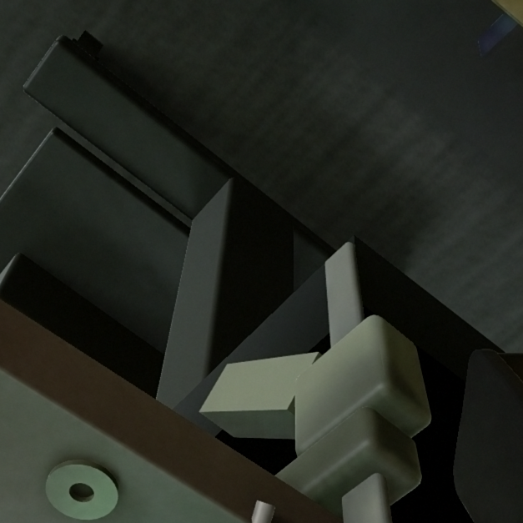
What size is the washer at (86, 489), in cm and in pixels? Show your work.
Actual span ≈ 2.0 cm
Opposite edges: (45, 482), (118, 496)
Apparent span = √((118 − 45)² + (496 − 482)²) = 74 px
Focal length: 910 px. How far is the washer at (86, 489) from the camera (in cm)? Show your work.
Distance = focal length × actual span / apparent span = 910 × 2.0 / 74 = 24.6 cm
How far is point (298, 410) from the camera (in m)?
0.313
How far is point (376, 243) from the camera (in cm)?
111.3
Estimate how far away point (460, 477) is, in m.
0.118
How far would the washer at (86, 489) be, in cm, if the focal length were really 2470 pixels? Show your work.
Distance = focal length × actual span / apparent span = 2470 × 2.0 / 74 = 66.8 cm
